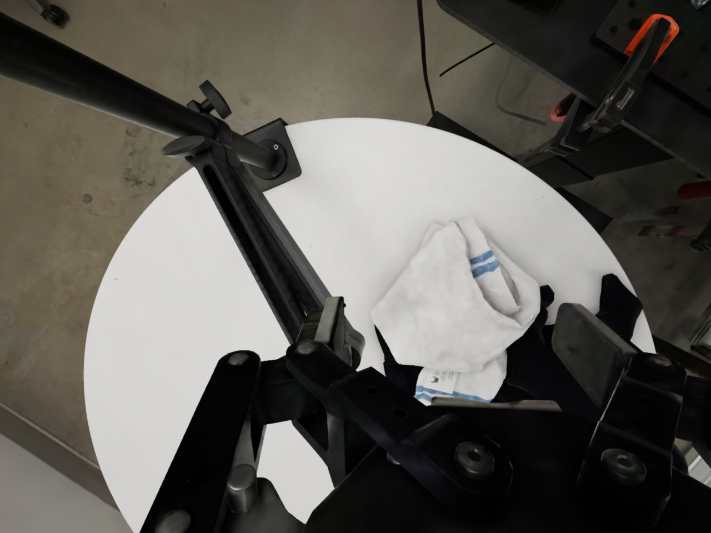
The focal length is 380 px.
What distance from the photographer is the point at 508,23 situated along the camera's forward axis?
0.373 meters

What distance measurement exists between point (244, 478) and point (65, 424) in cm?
191.9

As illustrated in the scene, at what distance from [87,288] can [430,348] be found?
4.677 feet

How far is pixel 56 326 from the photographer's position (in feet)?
4.773

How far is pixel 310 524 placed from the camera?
0.066 metres

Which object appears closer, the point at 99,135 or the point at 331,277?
the point at 331,277

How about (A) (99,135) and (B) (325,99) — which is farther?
(A) (99,135)

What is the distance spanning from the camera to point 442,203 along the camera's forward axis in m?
0.535

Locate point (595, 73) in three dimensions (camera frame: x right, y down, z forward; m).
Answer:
(0.232, -0.187, 0.369)

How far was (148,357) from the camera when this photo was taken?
62.3 centimetres

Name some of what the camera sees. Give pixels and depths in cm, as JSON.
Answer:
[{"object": "white cloth", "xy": [455, 311], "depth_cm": 47.5}, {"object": "black stand", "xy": [45, 59], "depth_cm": 19.1}]

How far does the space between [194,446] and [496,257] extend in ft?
1.568

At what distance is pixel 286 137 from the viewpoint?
0.543 meters

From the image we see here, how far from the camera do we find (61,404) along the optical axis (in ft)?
4.925

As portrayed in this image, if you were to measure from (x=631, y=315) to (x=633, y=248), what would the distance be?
847 mm

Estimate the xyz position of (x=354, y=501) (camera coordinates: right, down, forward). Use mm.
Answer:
(0, 42, 69)

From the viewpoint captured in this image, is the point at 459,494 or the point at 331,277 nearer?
the point at 459,494

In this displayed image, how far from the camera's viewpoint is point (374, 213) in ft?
1.799
